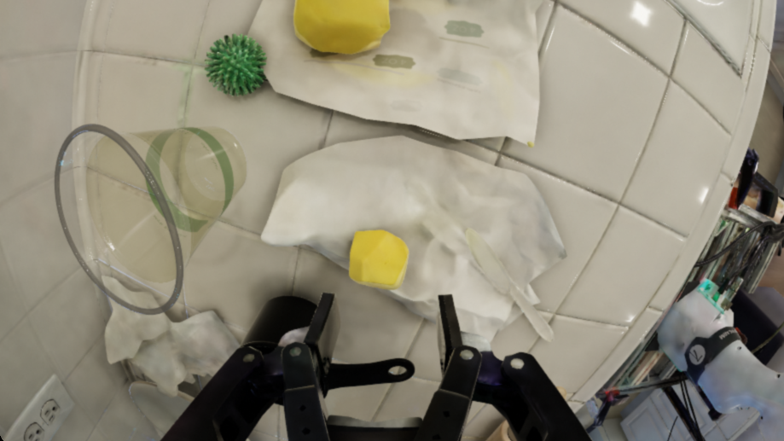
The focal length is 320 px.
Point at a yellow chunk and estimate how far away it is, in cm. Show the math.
Pixel: (388, 260)
Endpoints: (373, 287), (383, 230)
Apparent span = sqrt((383 - 373)^2 + (287 - 230)^2) = 58 px
True span: about 3.4 cm
Distance from the camera = focal length * true span / apparent span = 320 * 3.4 / 58 = 18.8 cm
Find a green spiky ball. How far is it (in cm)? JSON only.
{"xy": [225, 70], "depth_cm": 14.9}
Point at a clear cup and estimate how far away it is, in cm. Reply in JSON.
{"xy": [124, 194], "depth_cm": 14.1}
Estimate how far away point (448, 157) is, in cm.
19.7
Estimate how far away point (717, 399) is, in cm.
28.1
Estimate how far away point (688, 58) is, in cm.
16.6
